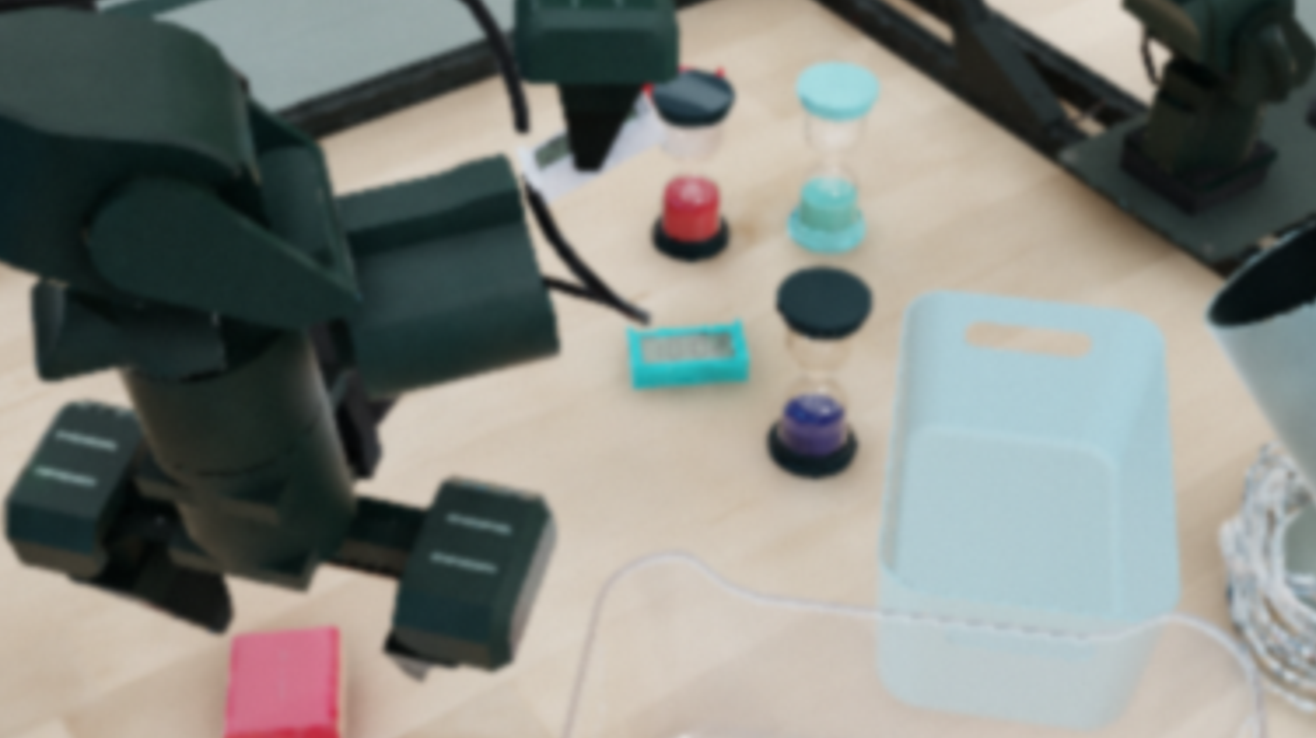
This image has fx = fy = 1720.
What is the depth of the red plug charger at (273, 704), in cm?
72.9
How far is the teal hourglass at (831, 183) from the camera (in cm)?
100.1
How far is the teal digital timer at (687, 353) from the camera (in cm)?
93.3
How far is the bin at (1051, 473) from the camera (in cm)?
78.7
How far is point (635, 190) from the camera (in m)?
1.049
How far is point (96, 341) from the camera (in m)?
0.484
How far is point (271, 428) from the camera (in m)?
0.518
